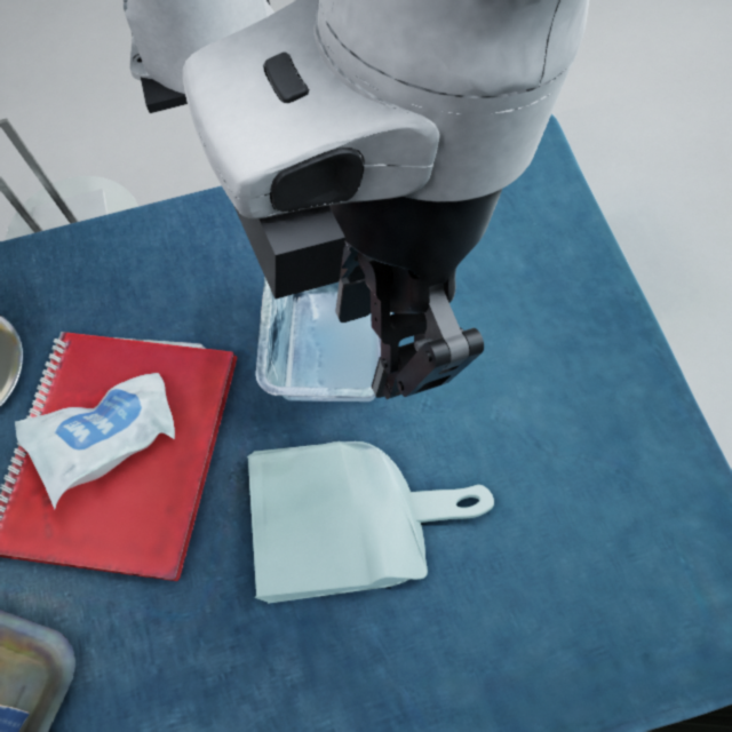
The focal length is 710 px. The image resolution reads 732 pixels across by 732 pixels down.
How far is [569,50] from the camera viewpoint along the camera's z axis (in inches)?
8.69

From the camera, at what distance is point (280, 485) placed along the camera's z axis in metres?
0.608

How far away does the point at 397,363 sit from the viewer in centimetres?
36.4

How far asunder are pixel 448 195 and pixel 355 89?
0.162ft

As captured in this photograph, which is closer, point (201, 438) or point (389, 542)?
point (389, 542)

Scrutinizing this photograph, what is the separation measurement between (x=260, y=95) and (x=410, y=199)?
2.55 inches

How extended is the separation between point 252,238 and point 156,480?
409 millimetres

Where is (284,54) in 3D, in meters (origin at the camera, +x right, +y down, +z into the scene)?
(-0.027, -0.103, 0.236)

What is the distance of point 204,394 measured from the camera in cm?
65.0

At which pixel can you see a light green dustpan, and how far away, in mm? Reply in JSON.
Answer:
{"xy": [337, 487], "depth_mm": 595}

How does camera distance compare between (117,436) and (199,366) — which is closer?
(117,436)

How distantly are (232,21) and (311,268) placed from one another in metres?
0.624

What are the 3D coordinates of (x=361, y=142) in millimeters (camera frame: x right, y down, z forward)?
(-1, -70, 224)

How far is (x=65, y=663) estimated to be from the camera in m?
0.556

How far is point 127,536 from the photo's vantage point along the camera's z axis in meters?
0.599

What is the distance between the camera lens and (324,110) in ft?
0.741

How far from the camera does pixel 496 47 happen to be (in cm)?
20.5
